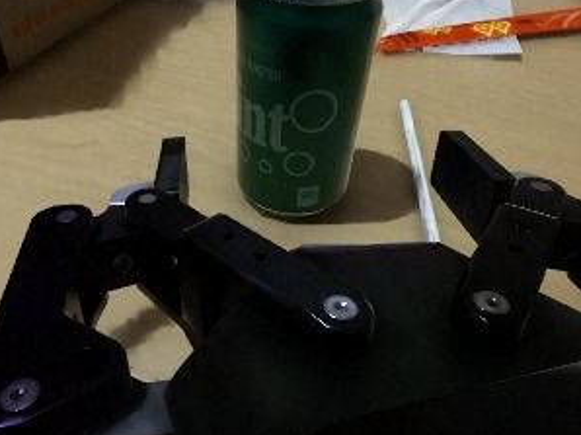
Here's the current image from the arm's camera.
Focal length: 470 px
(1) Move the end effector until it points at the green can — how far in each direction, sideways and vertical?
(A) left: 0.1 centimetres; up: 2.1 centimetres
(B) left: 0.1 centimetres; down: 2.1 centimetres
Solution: A
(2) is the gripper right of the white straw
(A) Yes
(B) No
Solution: B
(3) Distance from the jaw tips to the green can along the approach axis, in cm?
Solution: 1.1 centimetres
